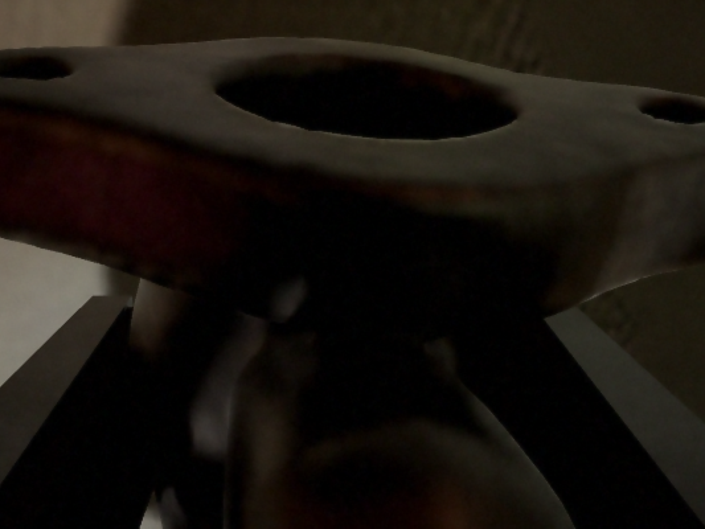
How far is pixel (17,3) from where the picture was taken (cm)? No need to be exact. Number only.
16

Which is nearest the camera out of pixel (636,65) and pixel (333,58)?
pixel (333,58)

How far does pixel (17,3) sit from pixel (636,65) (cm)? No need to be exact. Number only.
13

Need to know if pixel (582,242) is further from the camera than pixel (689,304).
no

